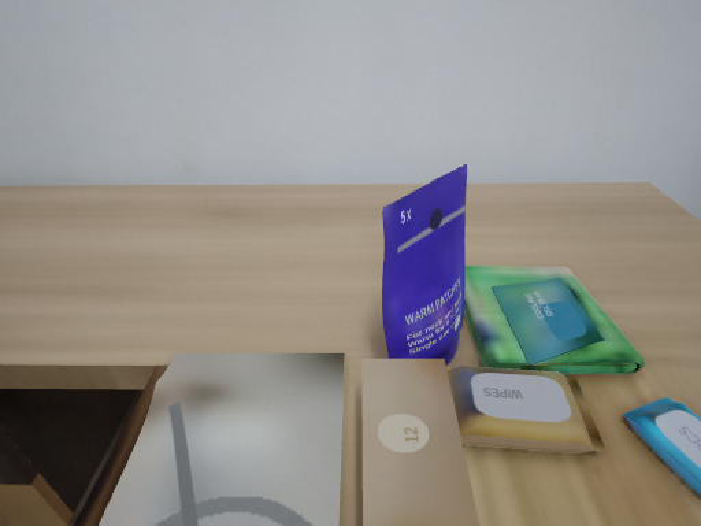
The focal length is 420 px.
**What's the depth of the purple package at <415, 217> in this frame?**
34.2 centimeters.

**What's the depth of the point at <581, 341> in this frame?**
40.9 centimeters.

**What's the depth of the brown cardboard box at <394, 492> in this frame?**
25.2 centimeters.

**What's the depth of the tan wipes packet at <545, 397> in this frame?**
35.8 centimeters.

